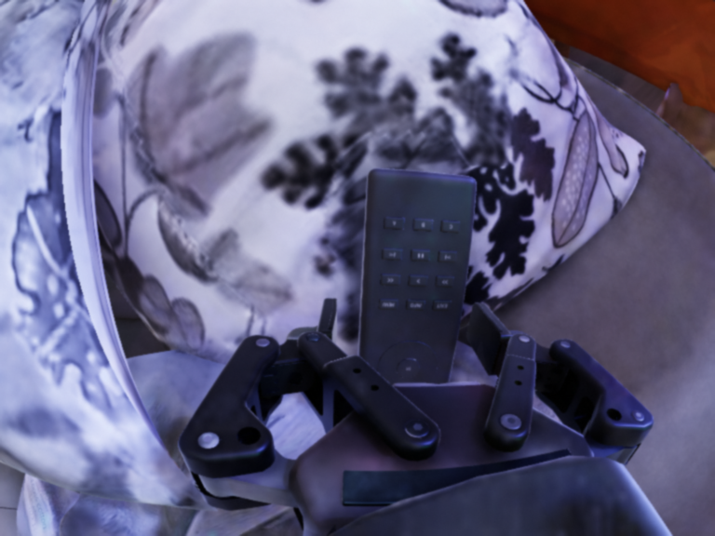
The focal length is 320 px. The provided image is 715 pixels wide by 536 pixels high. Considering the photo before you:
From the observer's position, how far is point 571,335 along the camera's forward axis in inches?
6.61

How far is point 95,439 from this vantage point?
6.6 centimetres

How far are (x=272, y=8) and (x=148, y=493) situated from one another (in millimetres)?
199

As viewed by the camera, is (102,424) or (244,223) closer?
(102,424)

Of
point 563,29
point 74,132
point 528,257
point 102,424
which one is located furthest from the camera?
point 563,29

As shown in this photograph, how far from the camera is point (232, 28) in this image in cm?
11.0

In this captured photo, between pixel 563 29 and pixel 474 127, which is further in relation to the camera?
pixel 563 29

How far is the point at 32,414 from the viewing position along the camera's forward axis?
2.12 inches

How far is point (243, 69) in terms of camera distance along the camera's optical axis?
0.390ft

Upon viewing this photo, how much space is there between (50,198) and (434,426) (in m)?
0.145

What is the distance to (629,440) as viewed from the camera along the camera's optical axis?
63mm

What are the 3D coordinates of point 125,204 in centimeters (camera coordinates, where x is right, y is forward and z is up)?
(-13.2, 14.6, 3.6)

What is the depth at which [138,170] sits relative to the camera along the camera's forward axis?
13.6 cm

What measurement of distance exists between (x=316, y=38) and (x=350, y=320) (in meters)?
0.144

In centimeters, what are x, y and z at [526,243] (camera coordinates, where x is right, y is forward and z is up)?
(9.4, 16.0, 1.4)

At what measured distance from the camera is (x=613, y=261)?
0.550 feet

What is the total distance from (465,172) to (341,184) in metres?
0.060

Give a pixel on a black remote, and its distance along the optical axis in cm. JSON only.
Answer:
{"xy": [422, 291], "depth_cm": 14.7}
